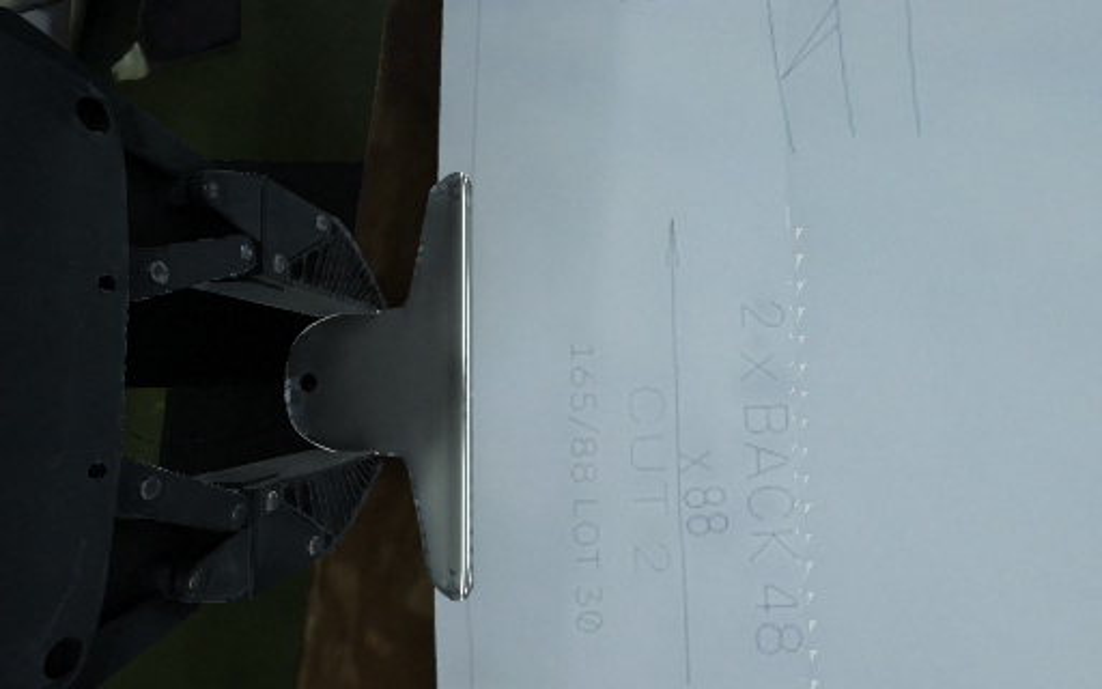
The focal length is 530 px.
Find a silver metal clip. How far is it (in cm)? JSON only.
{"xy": [379, 356], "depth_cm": 18.1}
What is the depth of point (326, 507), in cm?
14.7
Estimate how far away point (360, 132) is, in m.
1.110
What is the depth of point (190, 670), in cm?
107.3
